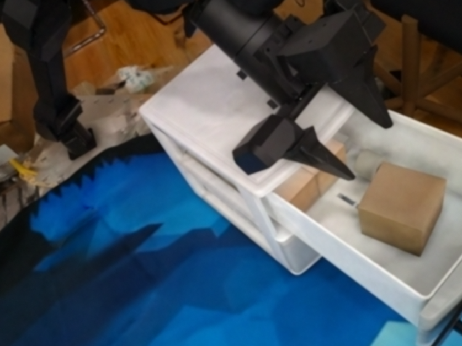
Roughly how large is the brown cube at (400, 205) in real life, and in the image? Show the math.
True size ≈ 7.9 cm
Edges: (385, 243), (415, 170)
Size in pixels = √((415 - 385)² + (243 - 170)²) = 79 px
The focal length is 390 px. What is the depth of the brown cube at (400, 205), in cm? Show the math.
Depth = focal length × true size / size in pixels = 390 × 7.9 / 79 = 39.0 cm
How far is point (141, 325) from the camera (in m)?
0.56
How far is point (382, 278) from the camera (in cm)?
31.9
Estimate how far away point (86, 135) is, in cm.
81.0
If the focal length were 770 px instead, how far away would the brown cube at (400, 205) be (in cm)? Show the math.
Depth = focal length × true size / size in pixels = 770 × 7.9 / 79 = 77.0 cm
